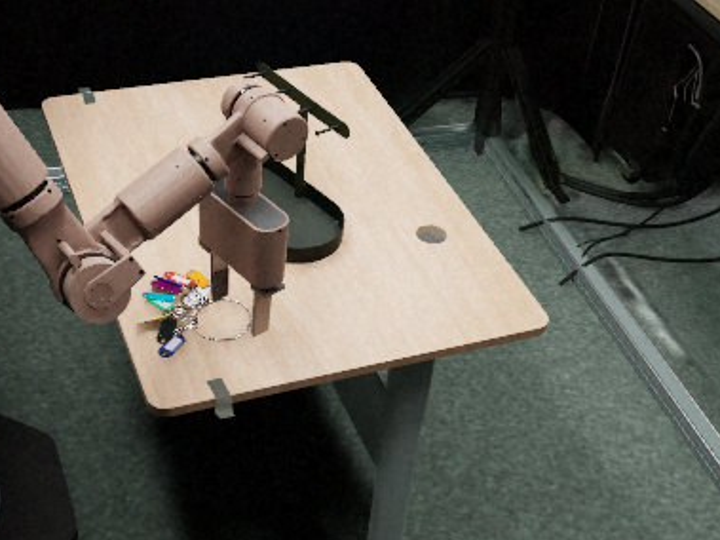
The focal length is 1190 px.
**Question:** From the camera, how far is the grey tape strip located at 217,385 (meters)? A rough figure will do.
**Answer:** Roughly 1.6 metres.

**Question:** Pixel 548,339 — depth (meters)? A rough figure will do.
**Answer:** 2.7 metres.

**Question:** So how far away from us is pixel 656,508 in this picture (meters)? A rough figure will do.
**Answer:** Its depth is about 2.3 metres.

**Question:** I want the one farther from the camera, pixel 489,109 or pixel 504,447.
**Answer:** It would be pixel 489,109.

**Question:** Say how far pixel 548,339 is from the grey tape strip located at 217,385. (in meters) A rough figure will do.
**Answer:** Roughly 1.3 metres.

**Question:** How far off is pixel 255,525 from whoever took this picture (meters)? A rough figure will do.
**Answer:** Roughly 2.2 metres from the viewpoint.

**Question:** how far is it pixel 361,417 to pixel 489,109
(in meters) A rough figure will do.
**Answer:** Estimated: 1.4 metres.

